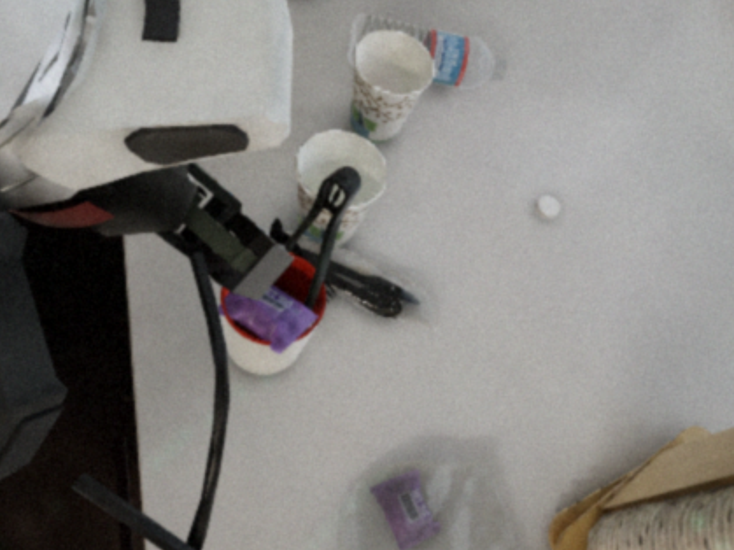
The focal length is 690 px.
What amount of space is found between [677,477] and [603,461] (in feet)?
0.45

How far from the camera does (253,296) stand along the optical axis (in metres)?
0.32

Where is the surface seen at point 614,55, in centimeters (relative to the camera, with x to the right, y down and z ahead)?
(35.3, -31.4, 96.2)

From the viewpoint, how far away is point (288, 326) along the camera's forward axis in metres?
0.58

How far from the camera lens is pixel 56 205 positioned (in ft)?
0.77

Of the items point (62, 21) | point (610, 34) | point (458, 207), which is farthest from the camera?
point (610, 34)

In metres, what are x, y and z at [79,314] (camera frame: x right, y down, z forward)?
(-0.620, 0.085, 1.540)

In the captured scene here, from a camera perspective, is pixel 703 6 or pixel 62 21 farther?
pixel 703 6

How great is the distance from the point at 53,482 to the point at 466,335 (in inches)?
40.55

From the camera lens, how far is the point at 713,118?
94.8cm

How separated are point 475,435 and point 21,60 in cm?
59.8

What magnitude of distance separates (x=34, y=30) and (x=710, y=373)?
786 mm

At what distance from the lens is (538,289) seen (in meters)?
0.77

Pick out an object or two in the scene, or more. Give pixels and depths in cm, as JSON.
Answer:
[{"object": "wrapped black cutlery", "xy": [358, 288], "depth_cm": 71.1}, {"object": "purple packet", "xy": [261, 319], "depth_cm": 57.5}]

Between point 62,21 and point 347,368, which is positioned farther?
point 347,368

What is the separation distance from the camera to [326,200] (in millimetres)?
539

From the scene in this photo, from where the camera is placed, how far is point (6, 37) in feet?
0.51

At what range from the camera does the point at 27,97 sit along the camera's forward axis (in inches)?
6.55
